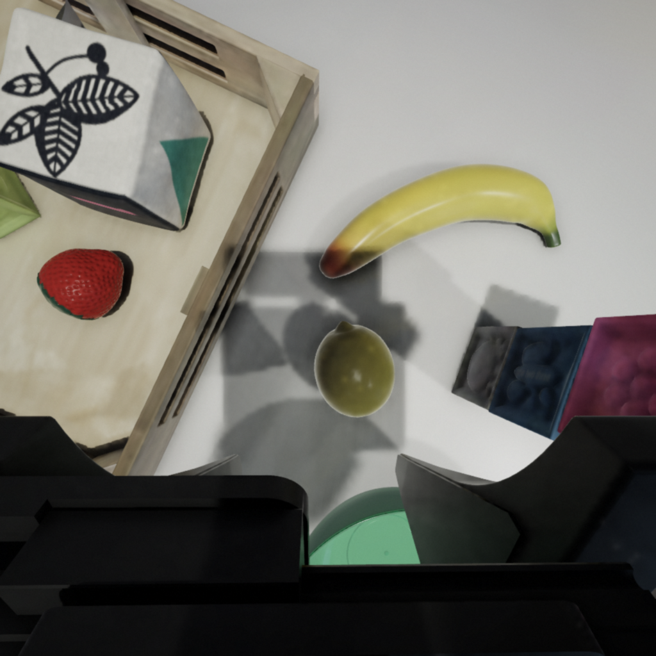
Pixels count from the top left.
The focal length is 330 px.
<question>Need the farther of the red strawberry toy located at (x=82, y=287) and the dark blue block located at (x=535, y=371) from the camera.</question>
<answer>the red strawberry toy</answer>
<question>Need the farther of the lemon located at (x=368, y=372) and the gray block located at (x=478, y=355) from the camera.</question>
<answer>the gray block</answer>
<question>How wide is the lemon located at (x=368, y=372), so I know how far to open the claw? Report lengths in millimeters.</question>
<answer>around 53 millimeters</answer>
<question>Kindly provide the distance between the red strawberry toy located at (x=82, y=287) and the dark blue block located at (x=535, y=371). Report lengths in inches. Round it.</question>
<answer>around 10 inches</answer>
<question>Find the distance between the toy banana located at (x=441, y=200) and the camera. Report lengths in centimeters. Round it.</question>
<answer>around 22 centimeters</answer>
